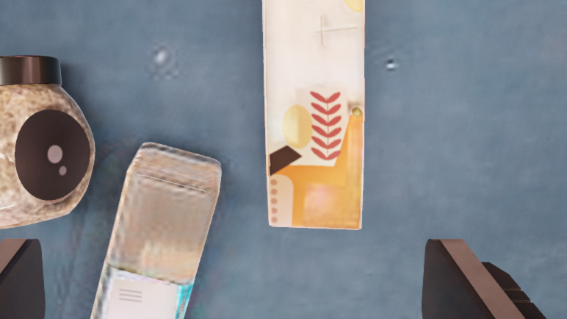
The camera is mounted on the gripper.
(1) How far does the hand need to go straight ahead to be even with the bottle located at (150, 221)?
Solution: ~21.1 centimetres.
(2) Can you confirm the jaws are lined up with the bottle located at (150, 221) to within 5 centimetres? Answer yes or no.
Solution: No.
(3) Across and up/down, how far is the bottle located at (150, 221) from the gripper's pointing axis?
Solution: Left 5.3 centimetres; down 8.6 centimetres.
